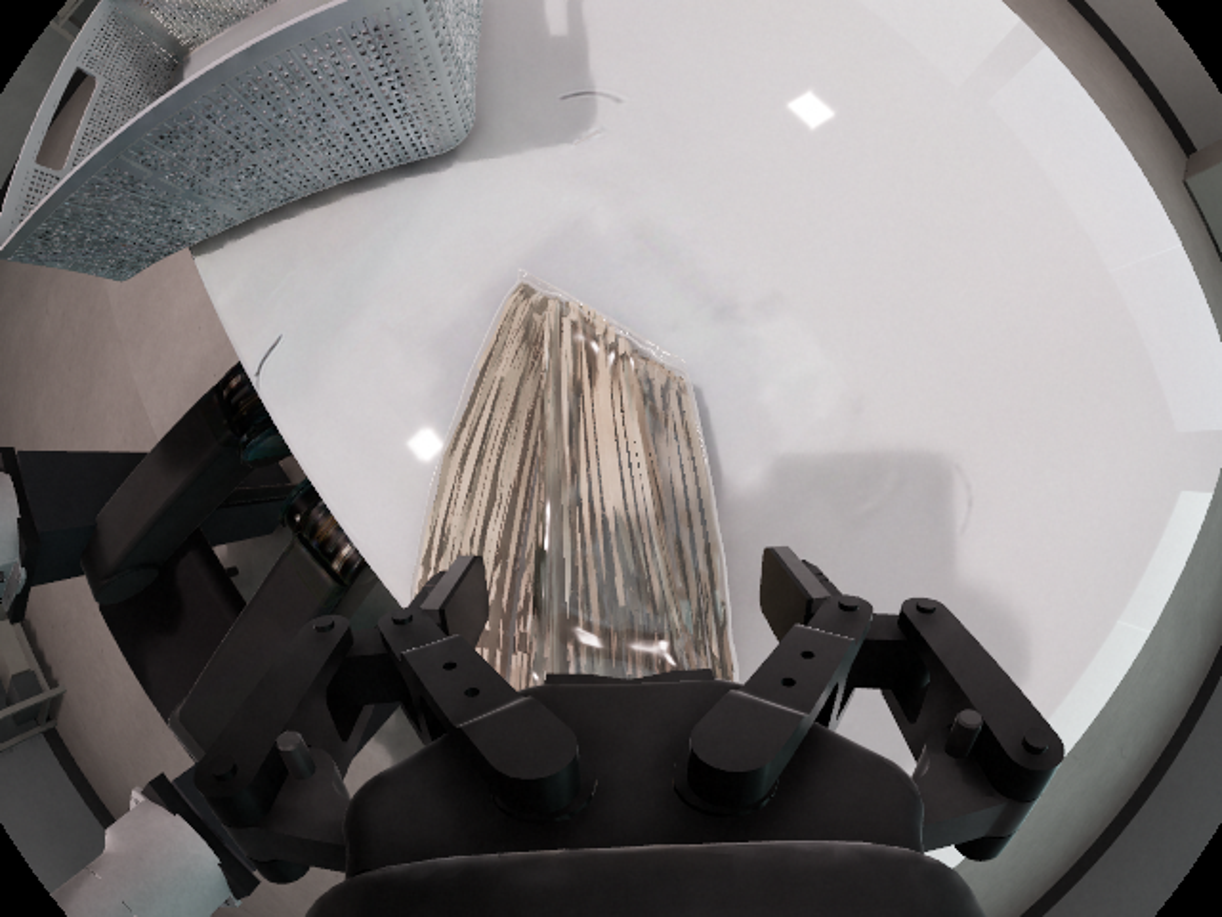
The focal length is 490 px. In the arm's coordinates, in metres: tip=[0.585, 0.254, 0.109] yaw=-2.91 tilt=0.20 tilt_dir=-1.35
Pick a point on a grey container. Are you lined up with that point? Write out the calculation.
Grey container: pixel (210, 140)
Spot straight below the gripper: (622, 554)
Error right in the picture ~ -0.194 m
Error up in the picture ~ 0.199 m
Picture right, in the arm's axes = (cos(yaw), sin(yaw)) = (cos(-2.91), sin(-2.91)) = (-0.973, -0.230)
Picture up, in the arm's axes = (-sin(yaw), cos(yaw)) = (0.230, -0.973)
Move = error right * picture right + error up * picture up = -0.194 * (-0.973, -0.230) + 0.199 * (0.230, -0.973) = (0.235, -0.149) m
Goal = tip + move = (0.585, 0.254) + (0.235, -0.149) = (0.820, 0.105) m
Distance to move = sqrt(0.235**2 + (-0.149)**2) = 0.278 m
Lined up (within 0.02 m)? 0.278 >= 0.02, so no
